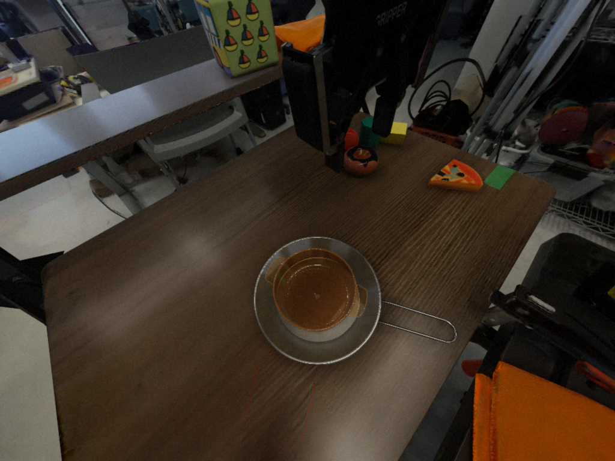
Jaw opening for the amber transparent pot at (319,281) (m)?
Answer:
about 0.086 m
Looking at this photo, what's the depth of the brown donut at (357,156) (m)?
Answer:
about 0.344 m
